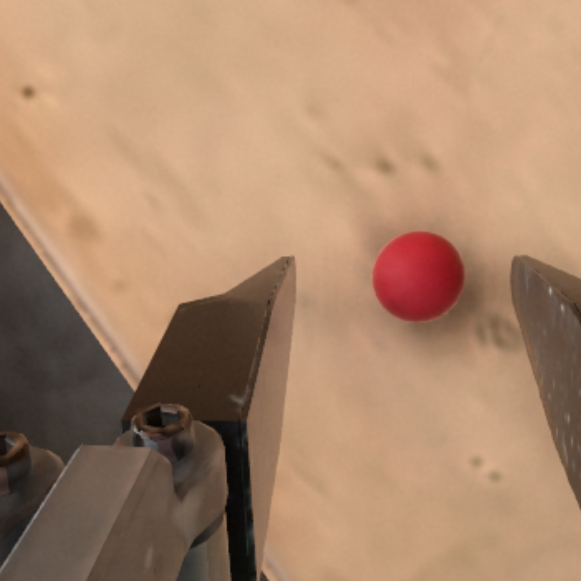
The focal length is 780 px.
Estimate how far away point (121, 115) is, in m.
0.14
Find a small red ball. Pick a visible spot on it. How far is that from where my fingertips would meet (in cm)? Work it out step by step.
Where the fingertips would meet: at (402, 271), depth ≈ 13.1 cm
Small red ball: at (437, 275), depth ≈ 12.4 cm
Forward = object depth - fingertip depth = 12.4 - 13.1 = -0.7 cm
Right of the fingertips ≈ 0.5 cm
Down from the fingertips ≈ 0.0 cm
Straight-line distance = √(forward² + right² + down²) = √((-0.7)² + 0.5² + 0.0²) = 0.9 cm
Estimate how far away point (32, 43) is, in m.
0.14
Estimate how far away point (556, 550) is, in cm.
14.6
